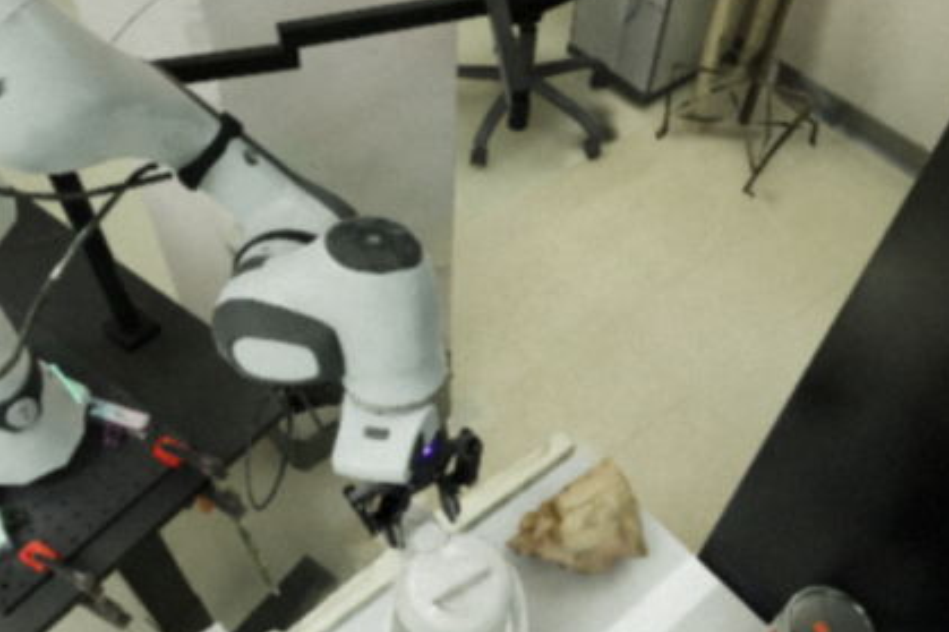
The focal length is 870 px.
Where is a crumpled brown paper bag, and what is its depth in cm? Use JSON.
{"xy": [601, 519], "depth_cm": 104.0}
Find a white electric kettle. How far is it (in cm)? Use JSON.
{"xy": [442, 585], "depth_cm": 82.2}
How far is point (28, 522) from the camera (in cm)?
109.9
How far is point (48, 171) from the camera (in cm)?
59.8
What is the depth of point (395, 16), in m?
1.008
